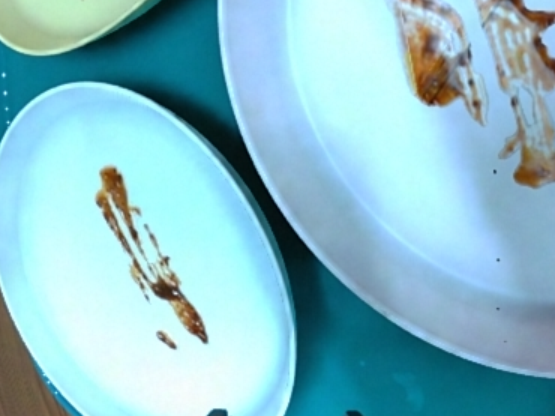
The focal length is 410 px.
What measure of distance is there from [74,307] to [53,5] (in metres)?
0.157

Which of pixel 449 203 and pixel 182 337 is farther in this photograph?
pixel 182 337

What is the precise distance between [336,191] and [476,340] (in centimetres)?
6.1

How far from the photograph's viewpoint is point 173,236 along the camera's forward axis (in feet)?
0.526

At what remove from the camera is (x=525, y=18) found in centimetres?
8.6

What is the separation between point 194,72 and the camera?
143 mm

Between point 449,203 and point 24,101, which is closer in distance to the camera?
point 449,203

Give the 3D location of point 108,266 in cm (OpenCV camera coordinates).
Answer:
(-7.9, 2.7, 18.1)

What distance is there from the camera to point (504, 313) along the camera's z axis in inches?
4.10

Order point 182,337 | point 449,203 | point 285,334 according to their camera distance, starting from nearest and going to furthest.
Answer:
point 449,203 → point 285,334 → point 182,337

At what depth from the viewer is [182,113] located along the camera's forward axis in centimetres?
14.9

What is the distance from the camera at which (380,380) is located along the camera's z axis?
0.143 meters

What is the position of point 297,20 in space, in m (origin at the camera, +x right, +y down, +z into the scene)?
(0.006, -0.060, 0.122)

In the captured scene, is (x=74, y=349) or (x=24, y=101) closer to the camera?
(x=24, y=101)

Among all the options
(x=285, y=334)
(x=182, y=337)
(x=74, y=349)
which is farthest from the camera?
(x=74, y=349)

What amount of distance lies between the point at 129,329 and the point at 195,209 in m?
0.080

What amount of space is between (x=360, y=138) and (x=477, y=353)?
70 mm

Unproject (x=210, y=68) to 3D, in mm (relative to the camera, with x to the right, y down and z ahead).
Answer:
(-24, -50, 140)

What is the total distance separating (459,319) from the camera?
0.106 meters

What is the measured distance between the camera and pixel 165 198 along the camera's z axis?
15.7 cm

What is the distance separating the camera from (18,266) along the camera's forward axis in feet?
0.682

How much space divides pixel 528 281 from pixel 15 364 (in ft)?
1.171

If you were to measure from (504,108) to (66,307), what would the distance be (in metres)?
0.225
